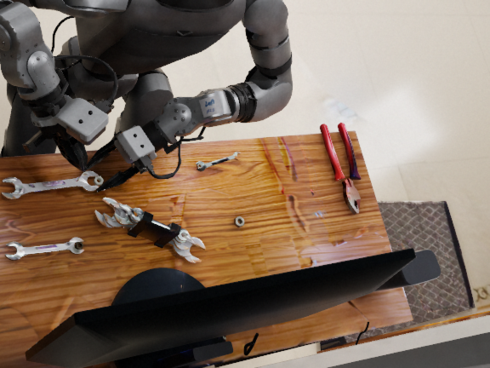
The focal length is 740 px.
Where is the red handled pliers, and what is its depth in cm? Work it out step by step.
Position in the image: (353, 206)
Endpoints: (348, 133), (354, 214)
Apparent span = √((354 − 348)² + (214 − 133)²) = 81 px
Physical span ≈ 16.6 cm
Distance from the camera = focal length × physical span / apparent span = 740 × 16.6 / 81 = 151.7 cm
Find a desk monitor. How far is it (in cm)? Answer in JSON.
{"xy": [183, 325], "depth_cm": 86.5}
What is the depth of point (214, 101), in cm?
117.3
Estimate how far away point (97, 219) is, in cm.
120.6
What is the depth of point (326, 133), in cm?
144.2
